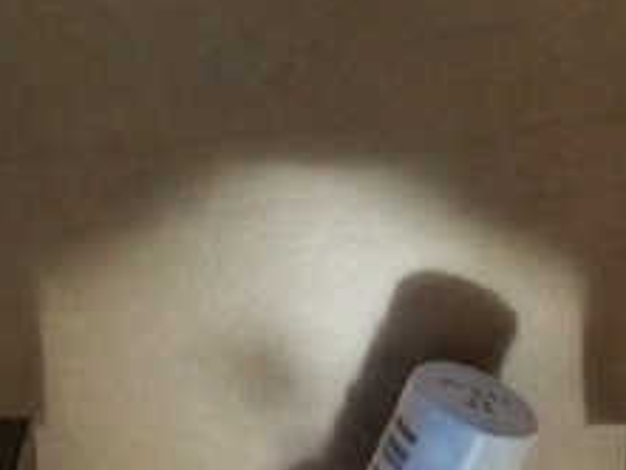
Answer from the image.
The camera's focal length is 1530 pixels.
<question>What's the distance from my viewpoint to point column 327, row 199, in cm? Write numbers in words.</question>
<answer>nineteen centimetres</answer>
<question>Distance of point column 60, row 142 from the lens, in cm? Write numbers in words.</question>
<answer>nineteen centimetres</answer>
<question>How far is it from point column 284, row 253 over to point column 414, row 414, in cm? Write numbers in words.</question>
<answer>three centimetres</answer>
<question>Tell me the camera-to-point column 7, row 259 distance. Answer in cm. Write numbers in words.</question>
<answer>nineteen centimetres</answer>
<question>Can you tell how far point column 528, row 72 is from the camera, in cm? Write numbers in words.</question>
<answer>eighteen centimetres</answer>
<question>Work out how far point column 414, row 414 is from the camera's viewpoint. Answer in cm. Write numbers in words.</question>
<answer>eighteen centimetres</answer>
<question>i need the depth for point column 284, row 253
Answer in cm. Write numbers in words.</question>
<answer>nineteen centimetres</answer>
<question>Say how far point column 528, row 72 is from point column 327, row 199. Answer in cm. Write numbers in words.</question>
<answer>three centimetres</answer>
